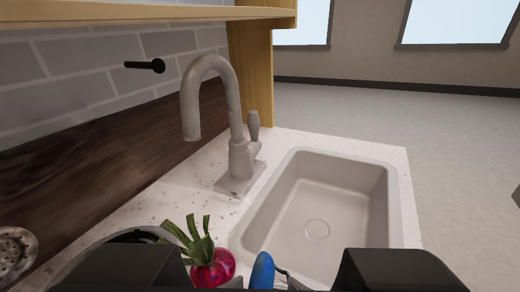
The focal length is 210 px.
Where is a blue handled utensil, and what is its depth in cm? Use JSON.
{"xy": [267, 270], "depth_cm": 16.0}
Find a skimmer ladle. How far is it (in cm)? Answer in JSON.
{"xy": [33, 249], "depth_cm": 18.3}
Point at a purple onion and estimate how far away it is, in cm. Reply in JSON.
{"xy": [209, 269], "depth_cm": 20.7}
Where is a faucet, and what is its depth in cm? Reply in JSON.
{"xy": [235, 121], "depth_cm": 29.3}
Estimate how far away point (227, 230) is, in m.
0.267
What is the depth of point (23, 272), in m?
0.176
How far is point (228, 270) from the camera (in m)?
0.212
